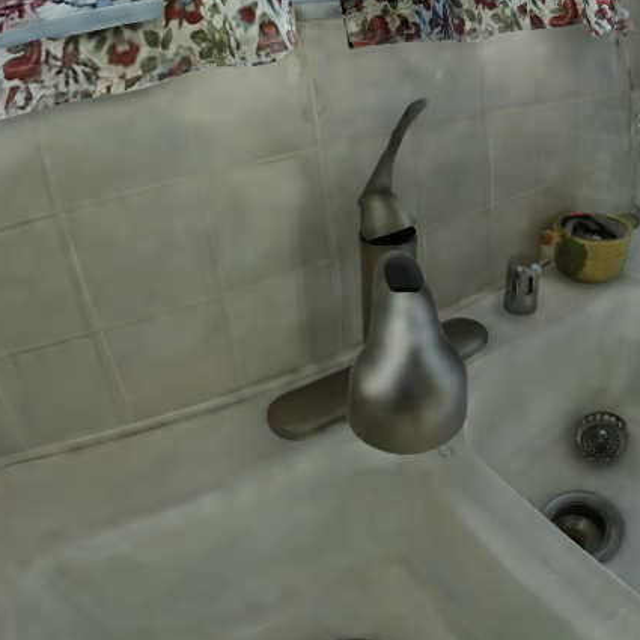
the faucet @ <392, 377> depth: 16.9cm
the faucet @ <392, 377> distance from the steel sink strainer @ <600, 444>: 55.0cm
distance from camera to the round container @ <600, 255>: 51.5cm
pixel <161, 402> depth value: 41.7cm
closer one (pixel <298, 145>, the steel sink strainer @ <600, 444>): pixel <298, 145>
